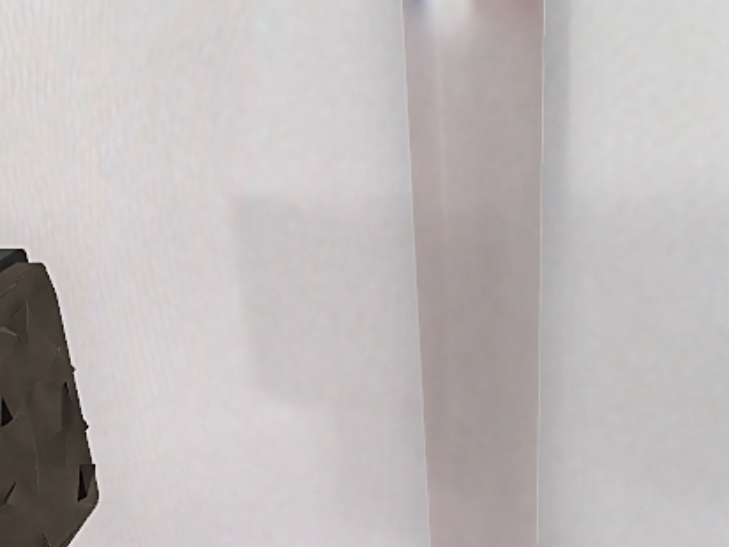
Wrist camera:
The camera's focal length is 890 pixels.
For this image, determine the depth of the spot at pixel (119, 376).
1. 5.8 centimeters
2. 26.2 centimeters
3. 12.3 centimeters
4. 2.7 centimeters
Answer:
3.
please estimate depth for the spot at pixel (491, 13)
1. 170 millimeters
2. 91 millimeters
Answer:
2.
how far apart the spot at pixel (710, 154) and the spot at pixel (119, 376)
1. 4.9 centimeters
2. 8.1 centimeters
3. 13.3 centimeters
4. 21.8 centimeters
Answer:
2.
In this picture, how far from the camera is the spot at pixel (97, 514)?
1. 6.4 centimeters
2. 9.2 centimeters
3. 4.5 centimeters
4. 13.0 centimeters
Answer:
4.
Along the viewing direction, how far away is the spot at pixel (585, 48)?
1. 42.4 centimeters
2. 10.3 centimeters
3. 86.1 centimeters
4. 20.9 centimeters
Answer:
2.
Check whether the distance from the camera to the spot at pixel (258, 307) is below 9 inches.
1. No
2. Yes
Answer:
2.
